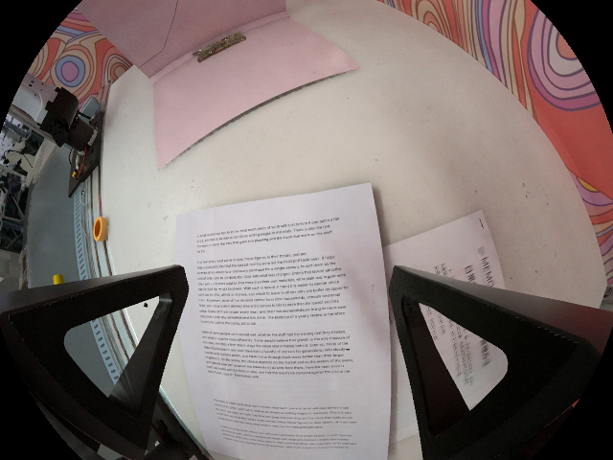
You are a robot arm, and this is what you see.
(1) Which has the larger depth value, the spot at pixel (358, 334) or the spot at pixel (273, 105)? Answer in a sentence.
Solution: That's the spot at pixel (273, 105).
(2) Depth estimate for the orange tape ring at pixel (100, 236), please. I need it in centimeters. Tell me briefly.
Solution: Around 22.6 cm.
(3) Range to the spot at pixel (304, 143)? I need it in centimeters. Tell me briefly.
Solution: Roughly 22.4 cm.
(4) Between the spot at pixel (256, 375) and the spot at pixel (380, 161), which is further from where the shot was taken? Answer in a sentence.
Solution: The spot at pixel (380, 161) is the more distant one.
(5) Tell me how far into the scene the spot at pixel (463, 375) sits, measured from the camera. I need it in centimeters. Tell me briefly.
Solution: Depth: 15.1 cm.
